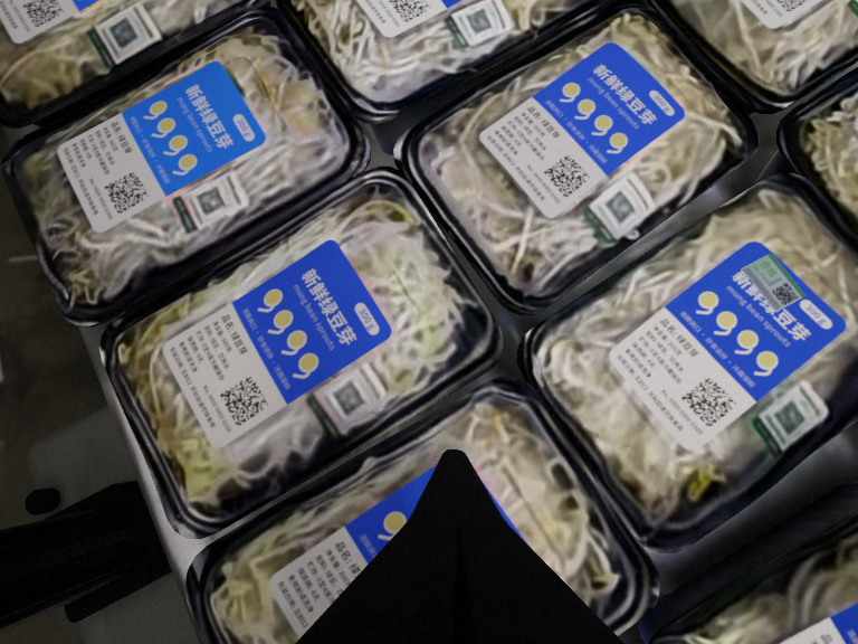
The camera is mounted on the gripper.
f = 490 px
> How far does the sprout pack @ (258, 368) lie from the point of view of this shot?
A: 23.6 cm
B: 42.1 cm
A: 23.6 cm
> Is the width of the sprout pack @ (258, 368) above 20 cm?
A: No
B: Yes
A: No
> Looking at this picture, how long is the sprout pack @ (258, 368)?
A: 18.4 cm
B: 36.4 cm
A: 18.4 cm
